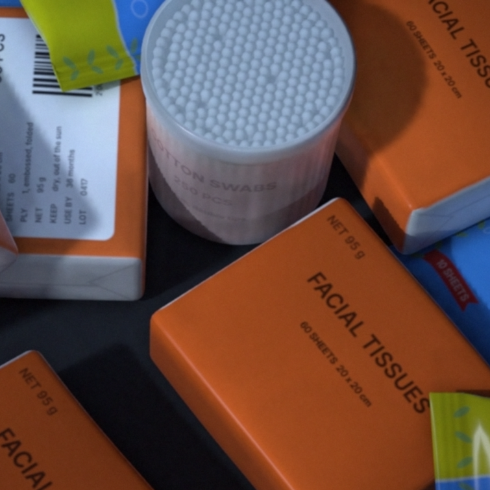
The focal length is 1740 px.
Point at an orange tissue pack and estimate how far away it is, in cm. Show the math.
Pixel: (357, 357)
Edges: (231, 459), (430, 296)
Size in the image = sqrt((430 - 231)**2 + (459 - 296)**2) = 257 px
Physical size ~ 9.4 cm
Depth = focal length * physical size / size in the image = 1740 * 9.4 / 257 = 63.6 cm
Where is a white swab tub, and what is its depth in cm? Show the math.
Pixel: (193, 75)
Edges: (141, 82), (355, 82)
Size in the image = 355 - 141 = 214 px
Physical size ~ 7.6 cm
Depth = focal length * physical size / size in the image = 1740 * 7.6 / 214 = 61.8 cm
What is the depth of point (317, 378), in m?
0.62
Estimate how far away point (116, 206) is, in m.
0.64
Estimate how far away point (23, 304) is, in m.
0.67
